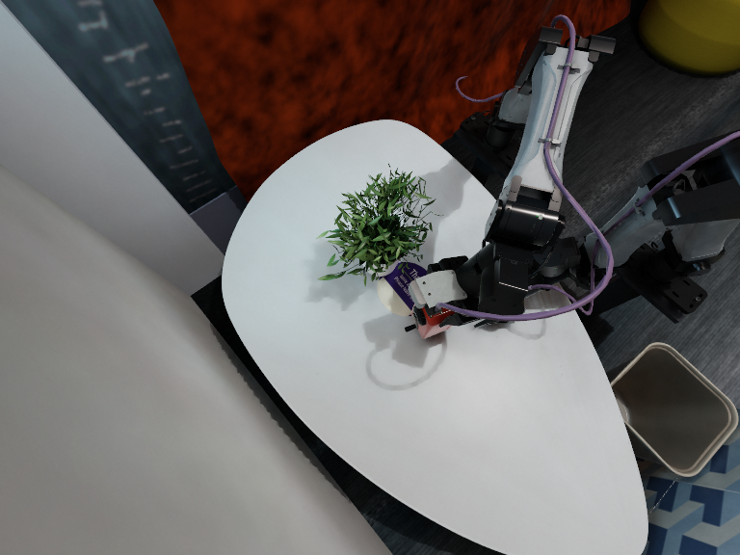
From where the camera stands, is the green plant at (376, 249) or the beige waste bin at (695, 410) closer? Return JSON.

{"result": "green plant"}

Depth estimate for the spot at (717, 58), please. Answer in mm. Return JSON.

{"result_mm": 1333}

Depth of the spot at (493, 446) minus depth of the spot at (106, 453)? Answer in mm. Return JSON.

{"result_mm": 398}

